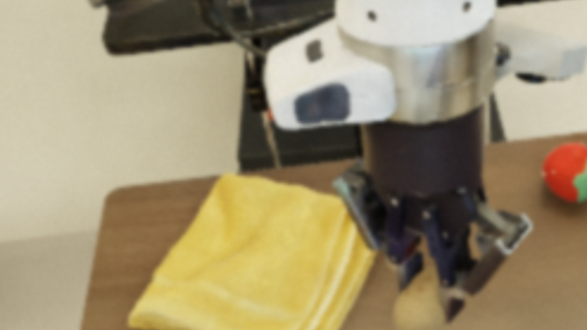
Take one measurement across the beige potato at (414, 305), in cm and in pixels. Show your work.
Actual size ≈ 3.2 cm
Edges: (395, 309), (439, 300)
Apparent size = √((439 − 395)² + (309 − 300)²) = 45 px
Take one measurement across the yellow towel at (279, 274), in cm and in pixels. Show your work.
Actual size ≈ 17.4 cm
Edges: (174, 244), (356, 296)
Apparent size = √((356 − 174)² + (296 − 244)²) = 189 px
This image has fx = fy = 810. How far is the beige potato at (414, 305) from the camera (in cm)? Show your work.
Distance from the camera = focal length × actual size / apparent size = 810 × 3.2 / 45 = 57.6 cm
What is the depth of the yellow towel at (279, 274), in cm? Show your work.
Distance from the camera = focal length × actual size / apparent size = 810 × 17.4 / 189 = 74.6 cm
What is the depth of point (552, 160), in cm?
73.7
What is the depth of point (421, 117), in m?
0.43
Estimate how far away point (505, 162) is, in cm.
79.7
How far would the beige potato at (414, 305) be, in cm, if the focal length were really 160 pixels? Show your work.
Distance from the camera = focal length × actual size / apparent size = 160 × 3.2 / 45 = 11.4 cm
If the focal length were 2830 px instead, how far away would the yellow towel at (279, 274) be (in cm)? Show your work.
Distance from the camera = focal length × actual size / apparent size = 2830 × 17.4 / 189 = 260.5 cm
